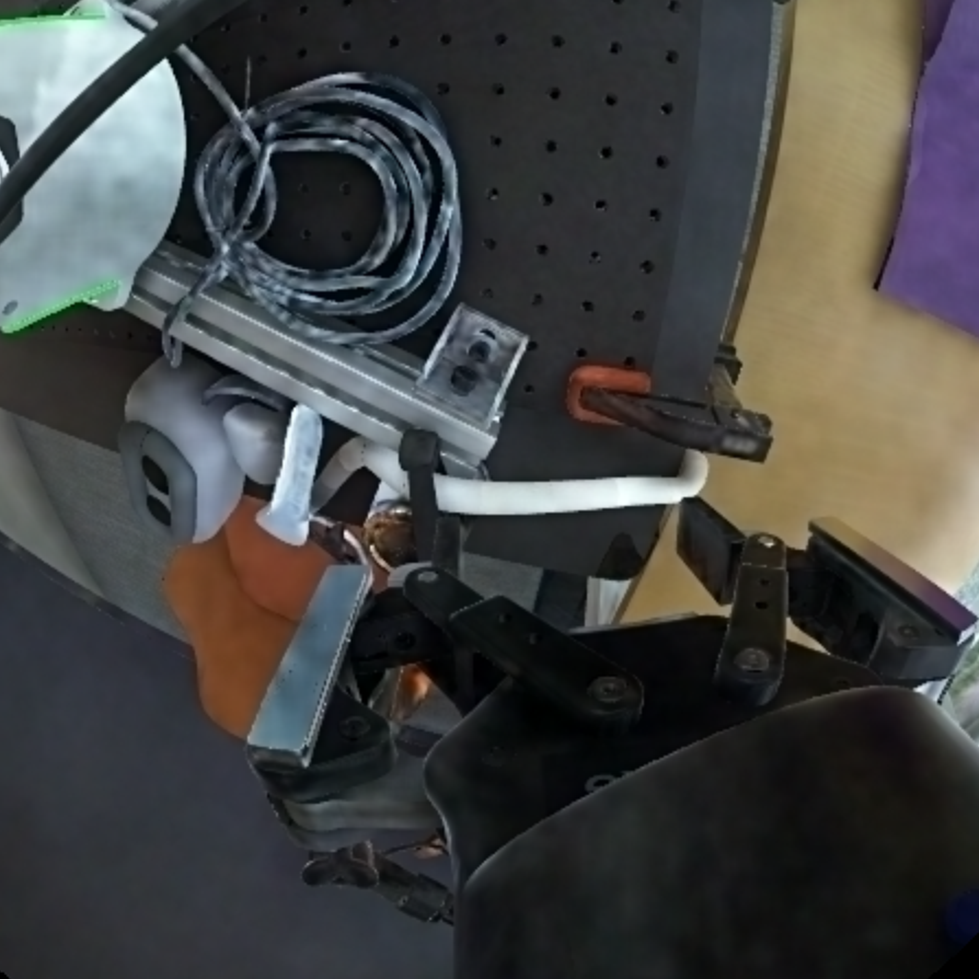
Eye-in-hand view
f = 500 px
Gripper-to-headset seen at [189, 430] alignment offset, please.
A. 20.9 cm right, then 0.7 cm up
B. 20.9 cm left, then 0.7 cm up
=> B. 20.9 cm left, then 0.7 cm up
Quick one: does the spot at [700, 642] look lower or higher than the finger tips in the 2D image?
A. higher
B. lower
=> B. lower
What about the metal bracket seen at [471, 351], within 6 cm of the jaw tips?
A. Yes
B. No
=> B. No
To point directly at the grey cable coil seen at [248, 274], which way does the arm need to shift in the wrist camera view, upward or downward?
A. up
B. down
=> A. up
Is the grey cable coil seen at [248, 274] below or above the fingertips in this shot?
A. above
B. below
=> A. above
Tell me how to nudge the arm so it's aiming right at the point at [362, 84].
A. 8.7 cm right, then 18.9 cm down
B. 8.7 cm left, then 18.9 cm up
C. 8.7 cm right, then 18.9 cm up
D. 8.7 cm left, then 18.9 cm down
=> B. 8.7 cm left, then 18.9 cm up
